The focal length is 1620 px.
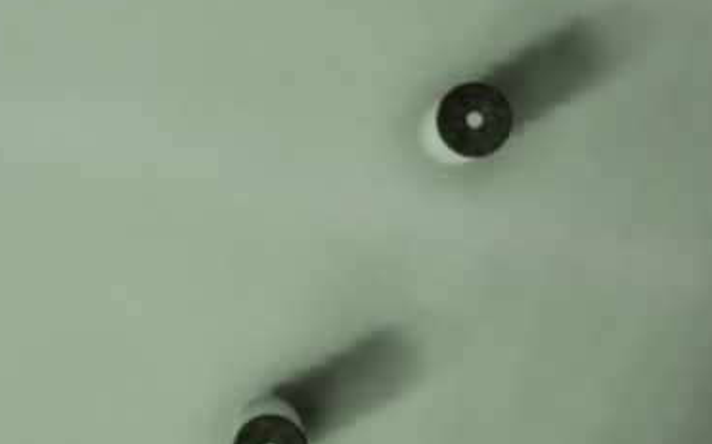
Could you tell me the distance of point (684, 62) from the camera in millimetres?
186

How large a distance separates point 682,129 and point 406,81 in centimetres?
3.2

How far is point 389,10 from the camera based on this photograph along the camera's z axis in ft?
0.604

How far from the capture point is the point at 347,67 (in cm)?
18.4

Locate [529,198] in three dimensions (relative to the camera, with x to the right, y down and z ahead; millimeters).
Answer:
(19, -3, 185)

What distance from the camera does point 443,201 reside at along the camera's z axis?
184 millimetres

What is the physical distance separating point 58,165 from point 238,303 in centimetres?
2.6

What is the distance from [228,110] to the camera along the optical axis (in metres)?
0.183

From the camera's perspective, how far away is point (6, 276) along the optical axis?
7.12 inches

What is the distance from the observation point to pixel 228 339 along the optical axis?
182 mm

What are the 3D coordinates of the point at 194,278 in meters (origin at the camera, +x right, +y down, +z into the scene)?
(-0.018, 0.006, 0.182)

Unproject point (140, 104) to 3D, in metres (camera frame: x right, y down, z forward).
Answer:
(-0.024, -0.013, 0.182)

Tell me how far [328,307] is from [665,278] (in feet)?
0.125

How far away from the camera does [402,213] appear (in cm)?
18.4

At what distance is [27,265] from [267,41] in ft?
0.122

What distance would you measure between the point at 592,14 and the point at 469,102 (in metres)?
0.028

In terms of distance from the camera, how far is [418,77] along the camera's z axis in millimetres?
184
